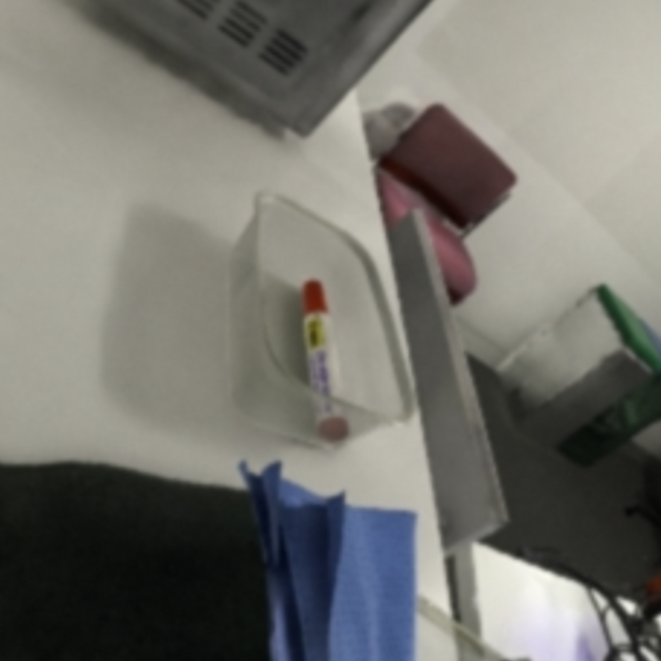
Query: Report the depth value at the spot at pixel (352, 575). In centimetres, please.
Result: Estimated at 20 centimetres.
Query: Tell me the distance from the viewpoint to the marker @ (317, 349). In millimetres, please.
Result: 402 millimetres from the camera.
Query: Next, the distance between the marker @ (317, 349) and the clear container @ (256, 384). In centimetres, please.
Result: About 9 centimetres.
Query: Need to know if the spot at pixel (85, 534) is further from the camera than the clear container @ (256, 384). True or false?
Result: False.
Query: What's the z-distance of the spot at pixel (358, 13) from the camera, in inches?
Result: 21 inches.
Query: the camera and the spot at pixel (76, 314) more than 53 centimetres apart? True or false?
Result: False.
